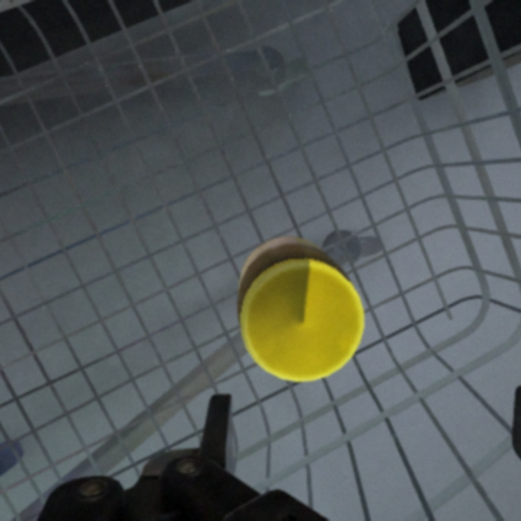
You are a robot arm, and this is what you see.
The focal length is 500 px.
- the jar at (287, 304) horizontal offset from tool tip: left: 2.0 centimetres
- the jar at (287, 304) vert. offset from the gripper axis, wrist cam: up: 0.8 centimetres
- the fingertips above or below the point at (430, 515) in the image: above
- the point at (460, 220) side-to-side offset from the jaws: right: 10.2 centimetres
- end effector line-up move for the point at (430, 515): right: 4.1 centimetres, down: 7.7 centimetres
